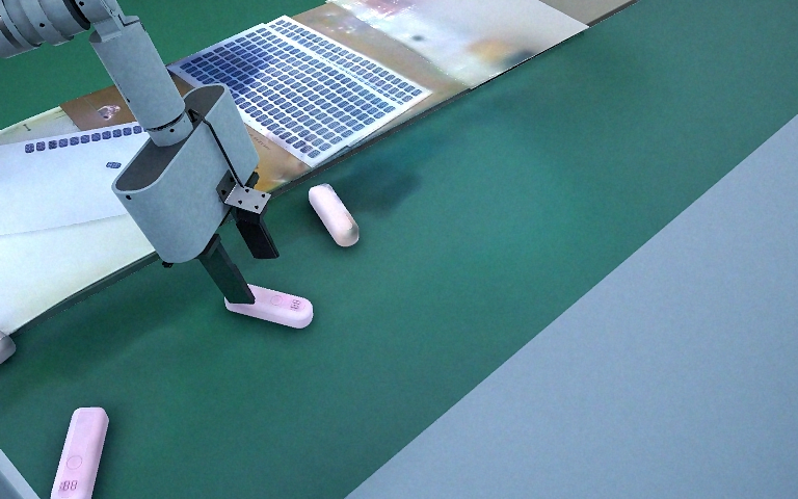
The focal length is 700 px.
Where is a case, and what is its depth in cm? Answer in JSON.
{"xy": [92, 429], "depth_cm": 64.1}
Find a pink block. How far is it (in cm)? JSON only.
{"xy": [337, 228], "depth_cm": 83.1}
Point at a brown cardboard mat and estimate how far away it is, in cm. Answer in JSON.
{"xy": [367, 40], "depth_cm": 113.3}
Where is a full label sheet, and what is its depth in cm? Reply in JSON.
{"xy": [288, 85], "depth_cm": 103.1}
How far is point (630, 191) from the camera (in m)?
0.943
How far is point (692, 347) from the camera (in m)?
0.760
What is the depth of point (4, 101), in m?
2.152
